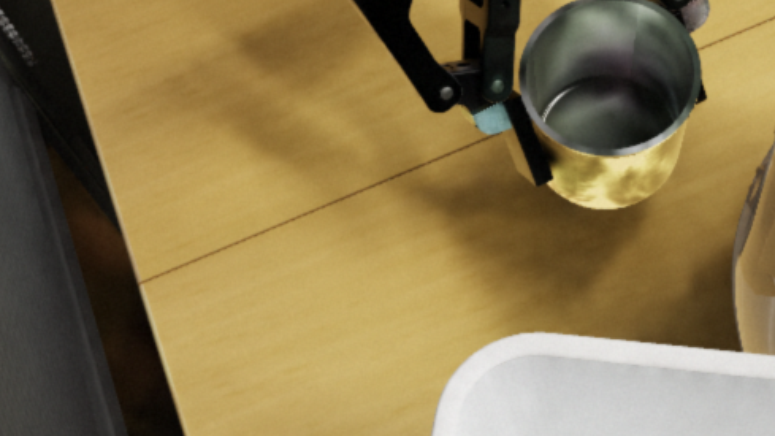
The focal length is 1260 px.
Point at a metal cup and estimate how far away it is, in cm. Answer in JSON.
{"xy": [628, 61], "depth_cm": 48.6}
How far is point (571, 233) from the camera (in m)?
0.51
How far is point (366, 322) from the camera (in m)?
0.52
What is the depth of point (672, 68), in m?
0.47
